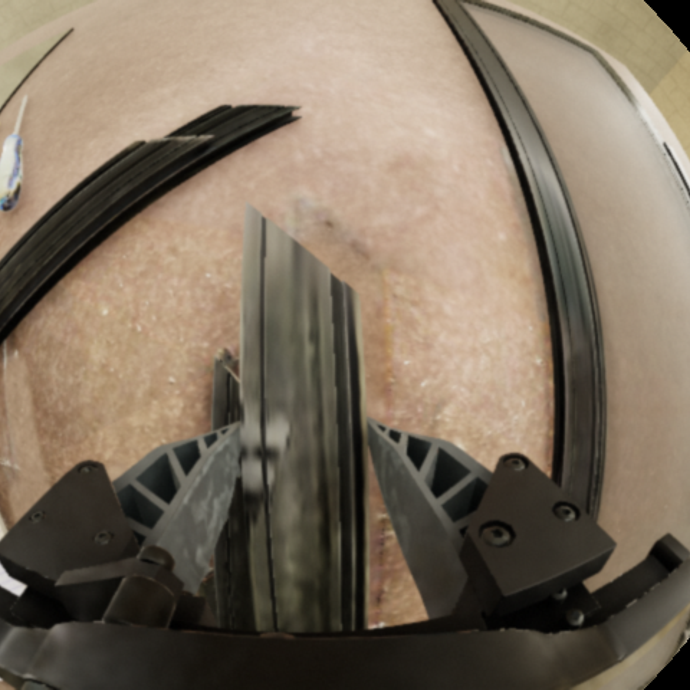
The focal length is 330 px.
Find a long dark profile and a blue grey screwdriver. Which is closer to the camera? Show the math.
Long dark profile: at (292, 302), depth ≈ 11.9 cm
Blue grey screwdriver: at (12, 174), depth ≈ 18.0 cm
Compare the depths: 11.9 < 18.0
Closer to the camera: long dark profile
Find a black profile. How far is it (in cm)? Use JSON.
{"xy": [168, 160], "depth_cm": 17.3}
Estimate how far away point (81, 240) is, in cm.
17.3
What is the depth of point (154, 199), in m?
0.192
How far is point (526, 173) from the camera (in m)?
0.191
